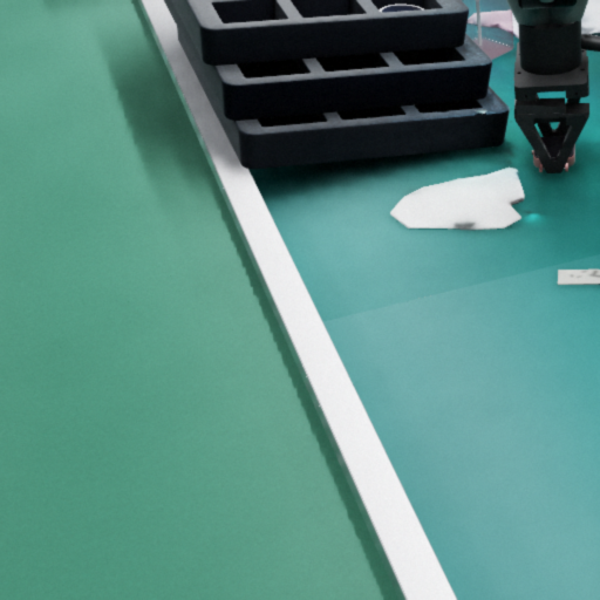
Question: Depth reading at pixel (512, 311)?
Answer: 4.0 feet.

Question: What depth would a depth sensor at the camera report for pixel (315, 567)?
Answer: 3.1 feet.

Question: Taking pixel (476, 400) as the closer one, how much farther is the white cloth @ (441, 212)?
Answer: 0.8 feet.

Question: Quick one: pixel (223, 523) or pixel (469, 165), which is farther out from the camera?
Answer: Pixel (469, 165).

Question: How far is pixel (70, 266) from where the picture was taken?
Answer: 4.3 feet.

